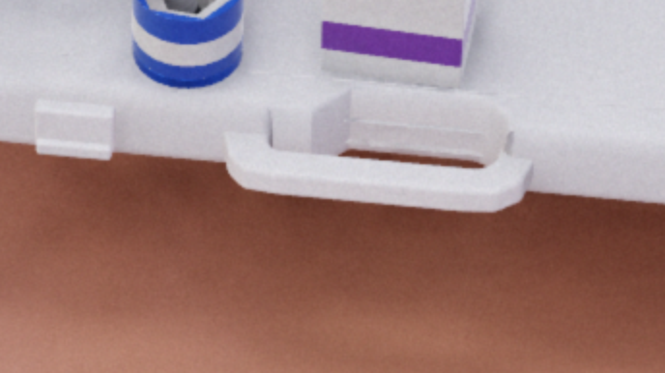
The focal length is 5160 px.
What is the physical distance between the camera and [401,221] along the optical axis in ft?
8.69

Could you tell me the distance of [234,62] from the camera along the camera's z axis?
7.876 ft

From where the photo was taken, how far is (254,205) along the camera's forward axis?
265.4 centimetres

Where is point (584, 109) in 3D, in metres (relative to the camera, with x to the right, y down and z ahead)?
(0.117, -0.036, 2.393)

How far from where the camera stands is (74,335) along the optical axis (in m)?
2.59

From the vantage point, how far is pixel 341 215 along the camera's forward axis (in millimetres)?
2651

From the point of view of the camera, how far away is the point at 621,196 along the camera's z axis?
2.40 meters

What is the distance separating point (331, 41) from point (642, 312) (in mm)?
298

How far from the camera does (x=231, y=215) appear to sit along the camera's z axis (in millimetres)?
2649

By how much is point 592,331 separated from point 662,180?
218mm

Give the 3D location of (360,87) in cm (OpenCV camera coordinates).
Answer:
(1.3, -4.6, 240.1)

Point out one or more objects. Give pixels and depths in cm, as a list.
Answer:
- striped cylindrical container (203, 41): 237.5 cm

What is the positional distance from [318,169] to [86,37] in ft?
0.42

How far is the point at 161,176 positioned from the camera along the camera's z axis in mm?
2667
